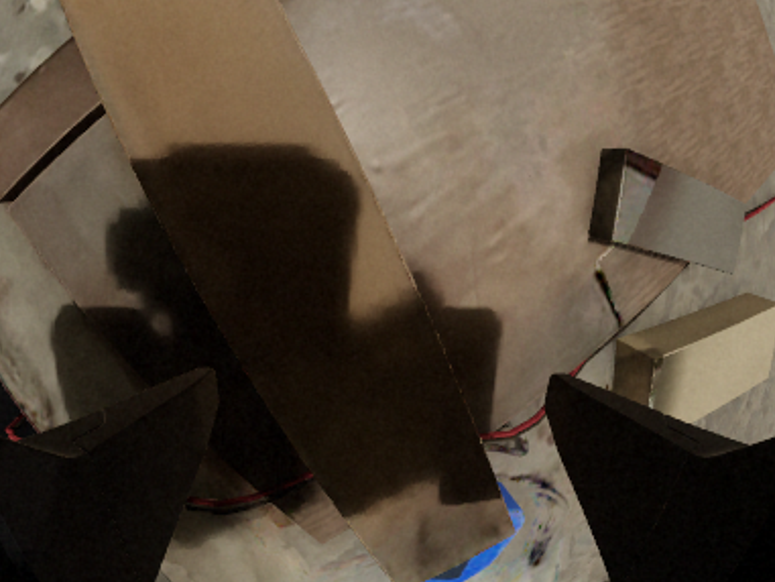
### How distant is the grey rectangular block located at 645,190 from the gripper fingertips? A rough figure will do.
15 centimeters.

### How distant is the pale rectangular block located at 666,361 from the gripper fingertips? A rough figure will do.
19 centimeters.

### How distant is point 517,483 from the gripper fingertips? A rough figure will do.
19 centimeters.

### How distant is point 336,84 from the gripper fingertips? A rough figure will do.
11 centimeters.

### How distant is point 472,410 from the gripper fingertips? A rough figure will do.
11 centimeters.

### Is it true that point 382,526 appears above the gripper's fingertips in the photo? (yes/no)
No.

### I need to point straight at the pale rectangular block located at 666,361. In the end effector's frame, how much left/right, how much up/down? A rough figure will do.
16 centimeters to the right; 4 centimeters down.

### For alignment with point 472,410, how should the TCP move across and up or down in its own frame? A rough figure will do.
5 centimeters to the right; 5 centimeters down.

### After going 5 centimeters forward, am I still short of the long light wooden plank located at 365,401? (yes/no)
No.

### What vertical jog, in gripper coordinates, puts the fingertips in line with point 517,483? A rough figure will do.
13 centimeters down.

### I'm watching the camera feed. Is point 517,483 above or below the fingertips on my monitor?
Below.

